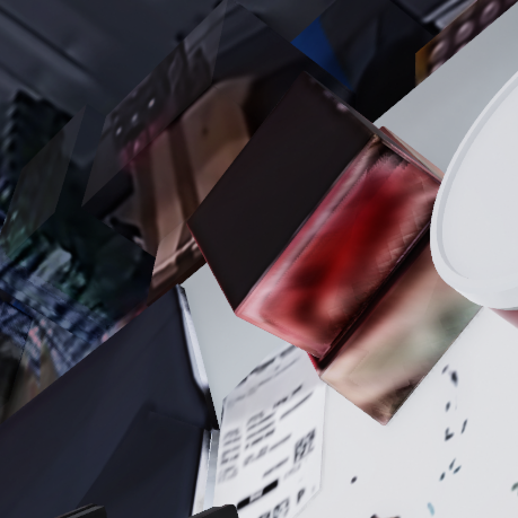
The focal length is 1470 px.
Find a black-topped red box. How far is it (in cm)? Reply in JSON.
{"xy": [288, 254], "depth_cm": 97.1}
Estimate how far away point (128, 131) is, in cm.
291.4
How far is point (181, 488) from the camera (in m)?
1.185
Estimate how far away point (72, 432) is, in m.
1.462
